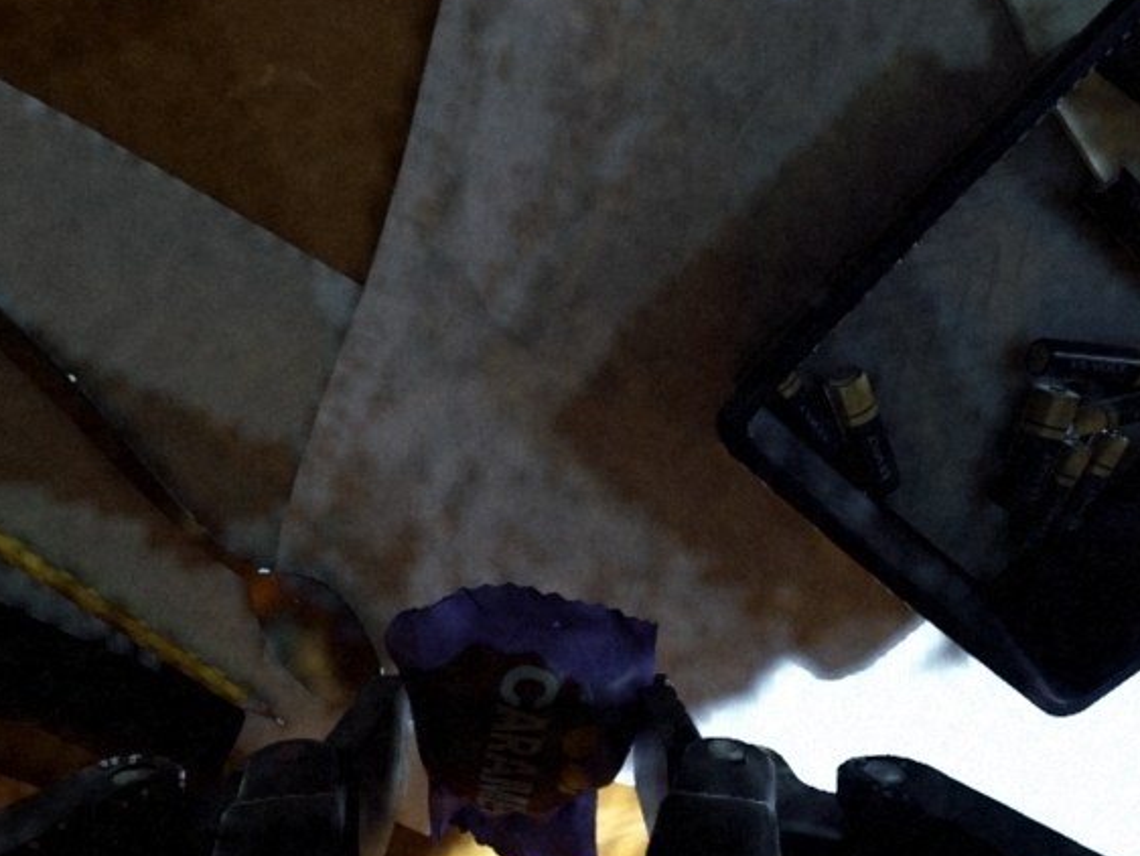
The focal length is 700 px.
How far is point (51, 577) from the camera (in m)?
0.282
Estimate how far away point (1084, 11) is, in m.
0.213
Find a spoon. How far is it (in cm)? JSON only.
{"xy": [339, 650], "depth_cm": 28.7}
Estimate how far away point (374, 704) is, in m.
0.120
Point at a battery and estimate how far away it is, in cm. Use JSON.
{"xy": [1084, 420], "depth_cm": 24.9}
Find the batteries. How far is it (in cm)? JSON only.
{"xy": [1118, 368], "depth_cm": 23.8}
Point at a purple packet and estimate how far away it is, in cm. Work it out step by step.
Location: (485, 729)
Edge pixels: (409, 704), (626, 757)
Apparent size = √((626 − 409)² + (757 − 704)²) = 223 px
True size ≈ 4.0 cm
Depth = focal length × true size ÷ apparent size = 700 × 4.0 ÷ 223 = 12.6 cm
